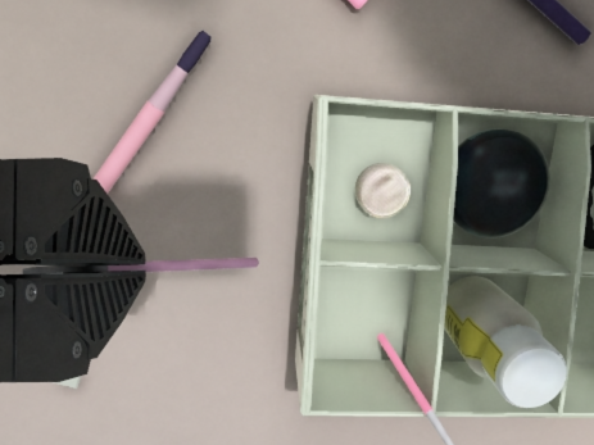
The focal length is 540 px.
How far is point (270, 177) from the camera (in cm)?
32.2
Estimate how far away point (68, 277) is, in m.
0.150
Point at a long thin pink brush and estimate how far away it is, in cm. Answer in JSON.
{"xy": [388, 350], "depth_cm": 33.9}
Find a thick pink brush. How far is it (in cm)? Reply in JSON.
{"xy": [134, 135], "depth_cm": 29.7}
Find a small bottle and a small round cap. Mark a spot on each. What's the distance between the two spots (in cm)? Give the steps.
Small bottle: pixel (488, 335), depth ~ 29.5 cm
Small round cap: pixel (391, 190), depth ~ 31.7 cm
Difference in the image plane ~ 9.5 cm
Depth difference = 31.7 - 29.5 = 2.2 cm
Straight-line distance = sqrt(difference in the image plane**2 + depth difference**2) = sqrt(9.5**2 + 2.2**2) = 9.8 cm
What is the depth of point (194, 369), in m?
0.351
